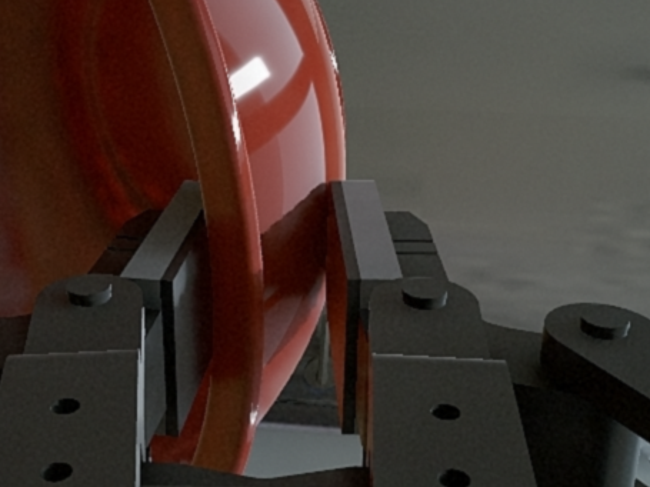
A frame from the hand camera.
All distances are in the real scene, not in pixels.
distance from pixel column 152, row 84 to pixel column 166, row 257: 0.099 m
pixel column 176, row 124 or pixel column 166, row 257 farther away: pixel column 176, row 124
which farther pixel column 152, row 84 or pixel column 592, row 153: pixel column 592, row 153
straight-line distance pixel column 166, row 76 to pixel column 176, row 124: 0.010 m
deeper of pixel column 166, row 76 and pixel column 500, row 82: pixel column 500, row 82
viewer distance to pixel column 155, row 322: 0.119 m
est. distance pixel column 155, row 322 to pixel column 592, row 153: 1.916 m
